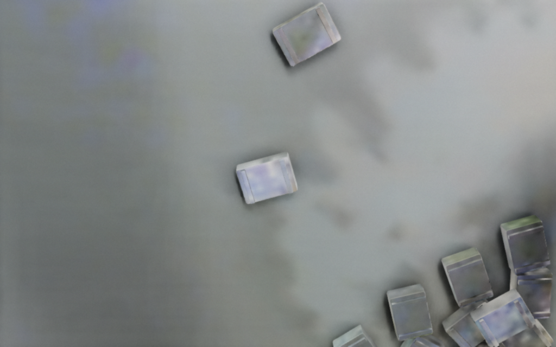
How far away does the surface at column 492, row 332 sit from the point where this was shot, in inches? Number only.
4.5

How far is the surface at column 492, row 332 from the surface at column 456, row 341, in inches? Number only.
0.3

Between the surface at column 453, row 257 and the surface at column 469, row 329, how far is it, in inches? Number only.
0.5

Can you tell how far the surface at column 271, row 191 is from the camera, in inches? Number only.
4.4

